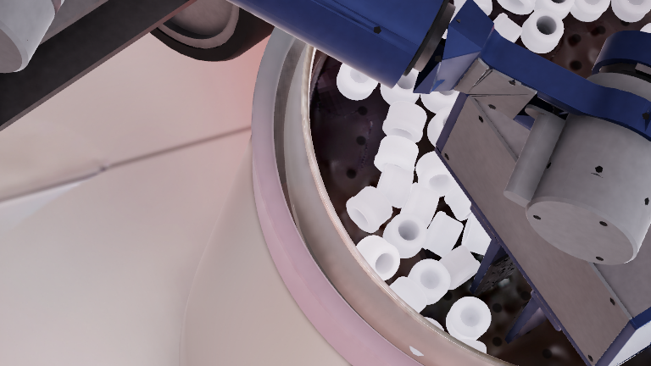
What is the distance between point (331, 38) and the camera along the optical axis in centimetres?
108.5

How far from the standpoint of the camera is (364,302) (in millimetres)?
1384

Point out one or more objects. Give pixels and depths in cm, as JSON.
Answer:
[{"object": "white plastic cap", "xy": [459, 321], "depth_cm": 139.8}, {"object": "white plastic cylinder", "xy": [401, 147], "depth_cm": 142.5}, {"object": "white hollow cylinder", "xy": [368, 202], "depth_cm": 140.9}]

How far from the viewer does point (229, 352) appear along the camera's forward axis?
152.9 cm

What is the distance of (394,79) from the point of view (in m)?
1.091

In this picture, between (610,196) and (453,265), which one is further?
(453,265)

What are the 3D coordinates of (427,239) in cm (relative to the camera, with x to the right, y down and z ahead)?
(5.9, 3.2, 141.3)

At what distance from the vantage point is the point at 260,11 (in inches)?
42.91

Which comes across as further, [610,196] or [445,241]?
[445,241]

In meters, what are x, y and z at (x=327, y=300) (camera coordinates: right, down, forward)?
(0.001, 0.065, 1.358)

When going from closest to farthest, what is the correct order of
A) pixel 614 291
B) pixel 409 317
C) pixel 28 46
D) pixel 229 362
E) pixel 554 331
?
pixel 28 46 → pixel 614 291 → pixel 409 317 → pixel 554 331 → pixel 229 362

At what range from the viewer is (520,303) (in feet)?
4.686

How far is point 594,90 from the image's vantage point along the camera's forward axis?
1.094 meters

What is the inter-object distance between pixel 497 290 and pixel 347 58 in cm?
36.7

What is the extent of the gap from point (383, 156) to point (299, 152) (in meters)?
0.061

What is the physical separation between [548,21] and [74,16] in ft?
1.002

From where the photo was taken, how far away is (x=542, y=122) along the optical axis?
3.609ft

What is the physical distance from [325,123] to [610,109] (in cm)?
38.0
